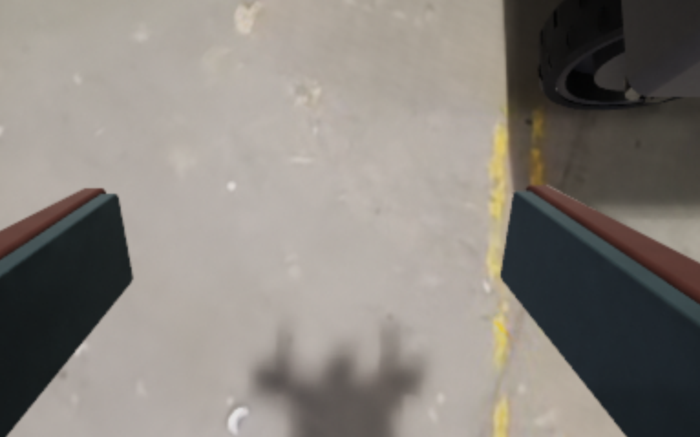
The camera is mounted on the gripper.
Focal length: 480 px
Say how far the surface at (x=55, y=269) is from the surface at (x=625, y=236). Measure in cm. Leave out the unit.

8.5

Tell me the distance from the viewpoint to the surface at (x=604, y=392). Measure in cm. Leave out the unit.

6.6

what depth is the surface at (x=55, y=269) at
Measure in cm. Leave out the unit.

7.0

I'd like the distance from the camera to the surface at (x=678, y=74). Measure in cm. Leave out the unit.

25.1

Is the surface at (x=583, y=364) at a shallower depth than the surface at (x=651, y=59)? Reply YES or NO.

YES

Work out how far the surface at (x=691, y=295) is from the camera's viewpoint. Measure in cm. Leave out the unit.

5.6

